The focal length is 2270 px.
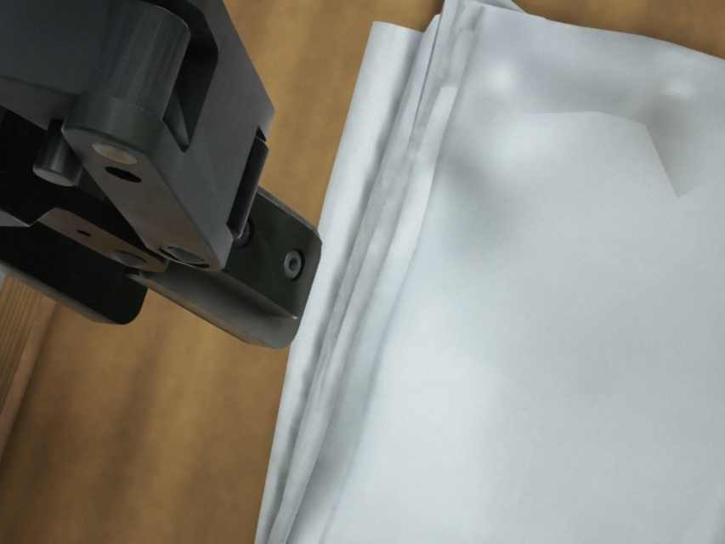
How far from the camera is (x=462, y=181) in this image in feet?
1.445

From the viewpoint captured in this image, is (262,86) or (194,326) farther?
(194,326)

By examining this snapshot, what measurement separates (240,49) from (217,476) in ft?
0.505

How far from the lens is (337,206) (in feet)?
1.465

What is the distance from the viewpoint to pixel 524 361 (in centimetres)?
42.9

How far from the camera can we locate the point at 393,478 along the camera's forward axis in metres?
0.425

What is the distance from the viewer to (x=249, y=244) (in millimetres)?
348

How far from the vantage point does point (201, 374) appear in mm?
440

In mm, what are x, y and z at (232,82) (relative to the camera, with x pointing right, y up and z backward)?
(-17, 25, -298)

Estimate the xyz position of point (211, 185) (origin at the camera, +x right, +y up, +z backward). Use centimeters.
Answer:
(-2.0, 1.1, -30.1)

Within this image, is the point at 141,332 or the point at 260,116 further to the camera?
the point at 141,332

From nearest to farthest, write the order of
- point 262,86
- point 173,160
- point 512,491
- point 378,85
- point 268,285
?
point 173,160 → point 262,86 → point 268,285 → point 512,491 → point 378,85

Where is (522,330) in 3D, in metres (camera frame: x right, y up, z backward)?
(0.030, -0.011, -0.431)

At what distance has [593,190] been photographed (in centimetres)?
43.8

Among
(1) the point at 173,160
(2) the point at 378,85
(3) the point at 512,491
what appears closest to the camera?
(1) the point at 173,160

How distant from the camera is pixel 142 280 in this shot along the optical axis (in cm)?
34.5

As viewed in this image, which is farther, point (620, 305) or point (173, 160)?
point (620, 305)

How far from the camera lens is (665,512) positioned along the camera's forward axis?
0.430 metres

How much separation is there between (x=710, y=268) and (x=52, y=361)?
12.9cm

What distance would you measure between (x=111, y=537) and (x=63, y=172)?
0.164 m

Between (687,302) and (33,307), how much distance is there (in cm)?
12.5

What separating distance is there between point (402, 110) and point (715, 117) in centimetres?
6.2

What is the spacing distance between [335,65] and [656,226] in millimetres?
72
